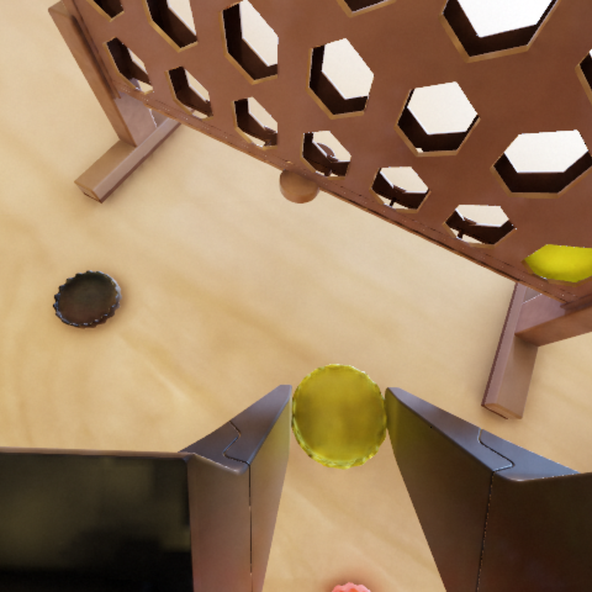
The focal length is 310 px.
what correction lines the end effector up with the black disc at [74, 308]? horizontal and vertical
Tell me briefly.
That's 13.2 cm to the left and 1.8 cm up.
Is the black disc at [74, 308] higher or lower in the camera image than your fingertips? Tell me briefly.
In the camera image, the black disc at [74, 308] appears higher than the fingertips.
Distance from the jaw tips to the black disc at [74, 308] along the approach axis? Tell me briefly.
5.8 cm.
